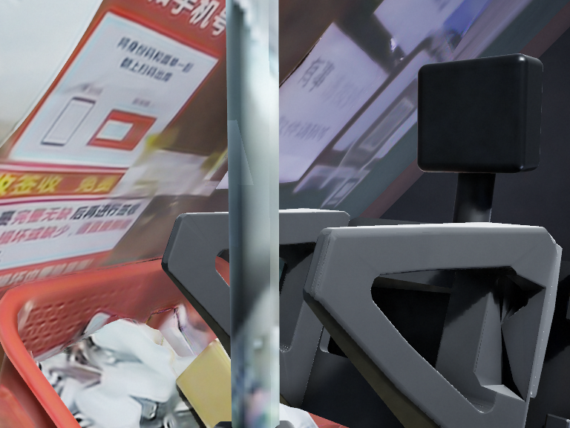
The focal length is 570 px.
[request] I want to know how far point (565, 190) is from the camera.
1) 184.3 cm
2) 333.1 cm
[reply] 1
[request] how far away is point (325, 414) from the camera in this shot
1) 27.8 cm
2) 66.0 cm
3) 42.8 cm
4) 18.1 cm
[reply] 4
[request] If I'm looking through this camera, how far away is point (465, 367)?
1) 14.4 cm
2) 6.8 cm
[reply] 1
[request] How far away from the viewer does point (274, 387) sit?
1) 10.2 cm
2) 18.8 cm
[reply] 1
[request] Quick one: point (270, 399) nearer the lens than point (428, 206)?
1) No
2) Yes
[reply] 2
[request] the depth at point (539, 240)?
1) 33.7 cm
2) 14.9 cm
3) 22.4 cm
4) 50.6 cm
[reply] 2
[request] Tell me how far it is between point (274, 387) and point (325, 414).
1) 14.5 cm
2) 24.4 cm
3) 8.6 cm
4) 40.9 cm
[reply] 3
